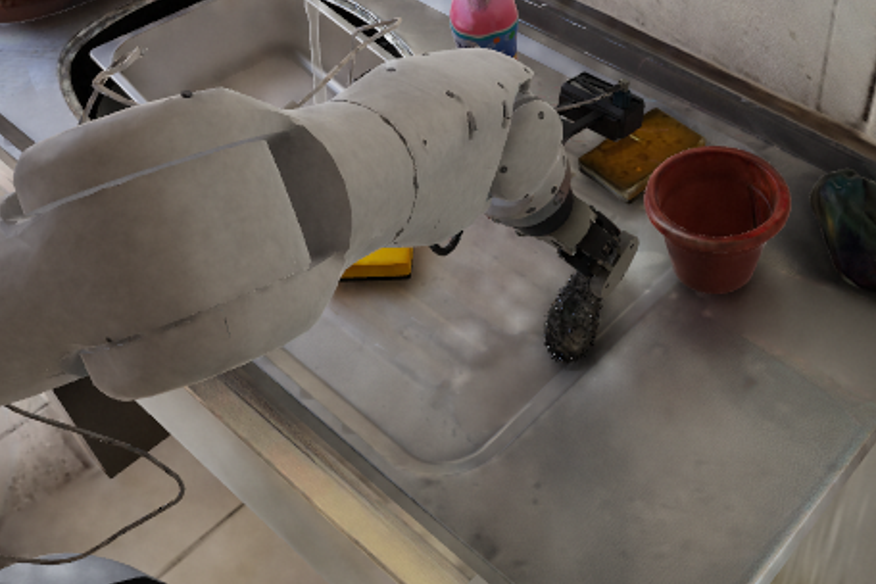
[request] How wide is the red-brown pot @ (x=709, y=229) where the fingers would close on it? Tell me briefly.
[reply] Close to 119 mm.
